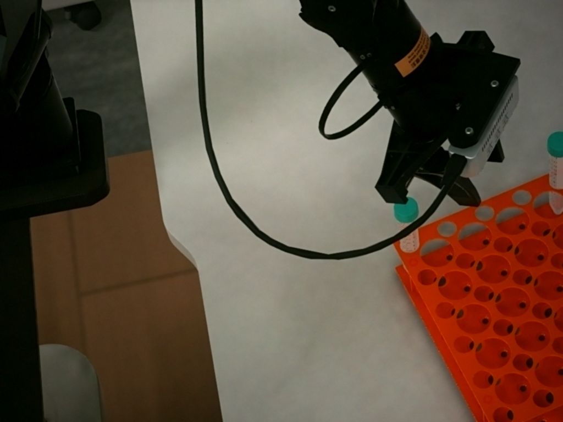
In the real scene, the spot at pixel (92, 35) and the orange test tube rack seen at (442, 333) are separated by 4.7 feet, point to point.
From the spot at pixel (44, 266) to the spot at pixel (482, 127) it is 4.5 feet.
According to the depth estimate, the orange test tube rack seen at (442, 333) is 4.3 feet from the camera.
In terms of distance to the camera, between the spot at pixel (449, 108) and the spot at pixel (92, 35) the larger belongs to the spot at pixel (92, 35).
